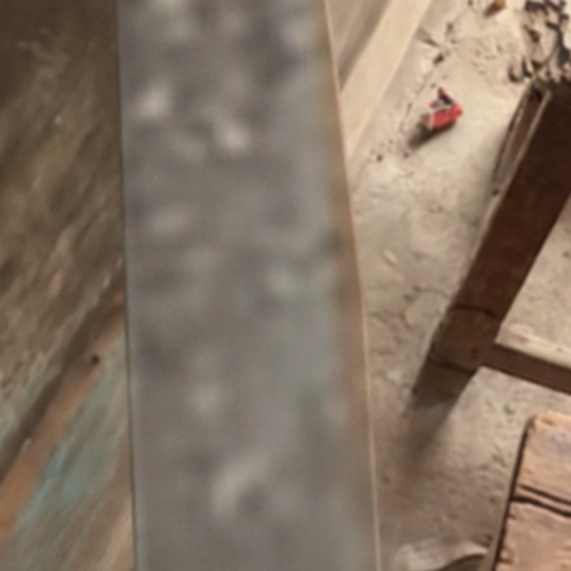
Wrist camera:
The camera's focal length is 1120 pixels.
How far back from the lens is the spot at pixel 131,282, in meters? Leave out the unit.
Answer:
0.106
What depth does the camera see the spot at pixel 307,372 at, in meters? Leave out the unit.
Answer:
0.103
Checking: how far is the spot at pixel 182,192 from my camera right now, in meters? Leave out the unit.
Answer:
0.108
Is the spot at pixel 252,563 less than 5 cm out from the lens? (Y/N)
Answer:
N
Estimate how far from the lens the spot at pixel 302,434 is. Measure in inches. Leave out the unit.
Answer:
4.0
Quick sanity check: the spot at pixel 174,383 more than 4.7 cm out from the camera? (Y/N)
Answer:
Y
